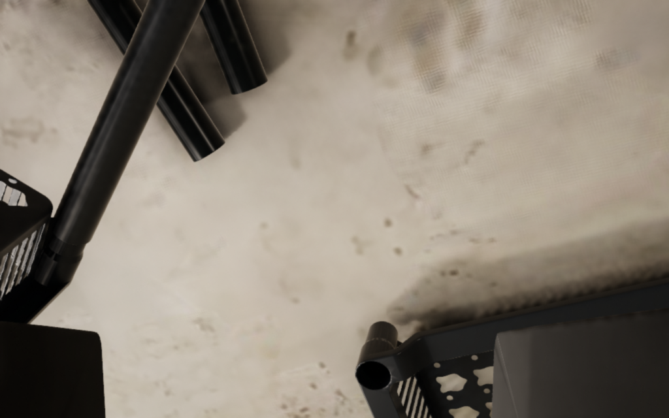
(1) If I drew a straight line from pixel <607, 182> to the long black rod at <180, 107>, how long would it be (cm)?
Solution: Approximately 19.1 cm
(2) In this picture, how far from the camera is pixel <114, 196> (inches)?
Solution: Approximately 14.7 in
